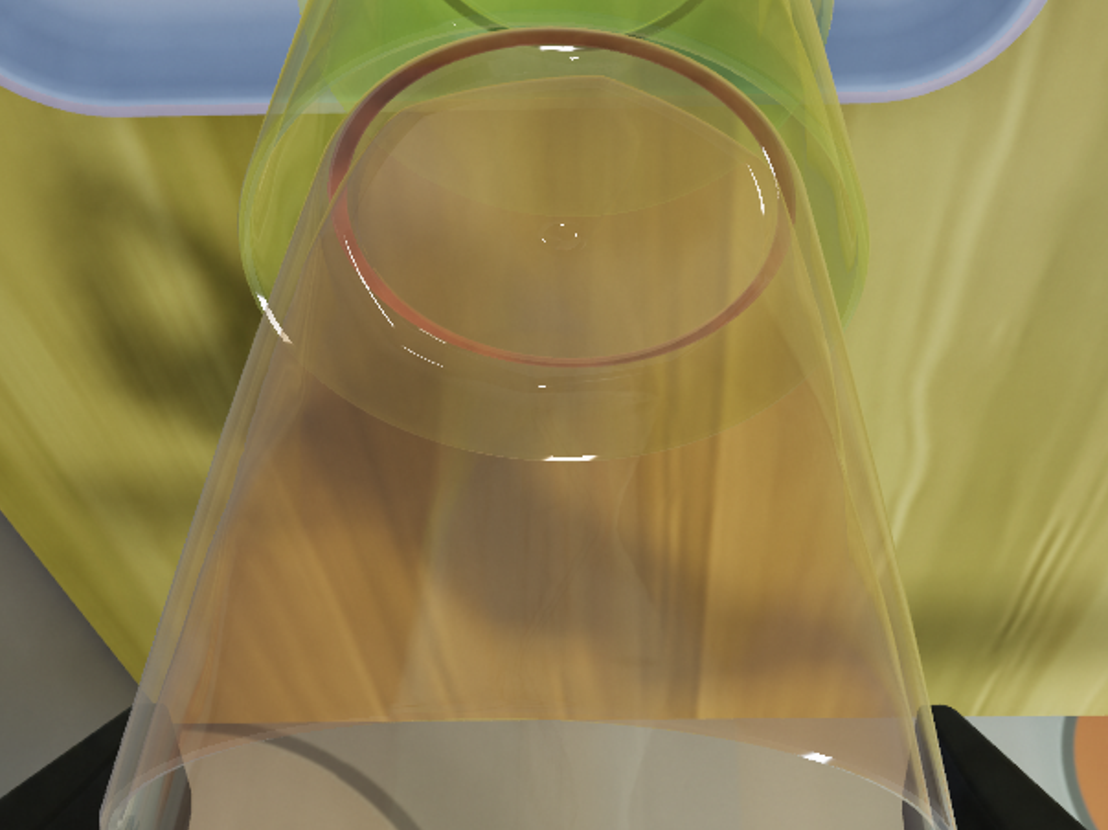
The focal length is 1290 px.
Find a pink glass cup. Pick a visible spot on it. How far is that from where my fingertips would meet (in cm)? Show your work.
Where the fingertips would meet: pixel (545, 749), depth ~ 12.6 cm
Pink glass cup: pixel (587, 419), depth ~ 9.5 cm
Forward = object depth - fingertip depth = 9.5 - 12.6 = -3.1 cm
Right of the fingertips ~ 0.5 cm
Down from the fingertips ~ -3.0 cm
Total distance = sqrt(forward**2 + right**2 + down**2) = sqrt((-3.1)**2 + 0.5**2 + (-3.0)**2) = 4.3 cm
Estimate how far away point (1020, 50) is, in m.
0.275
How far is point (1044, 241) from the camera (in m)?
0.323
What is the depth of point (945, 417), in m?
0.385
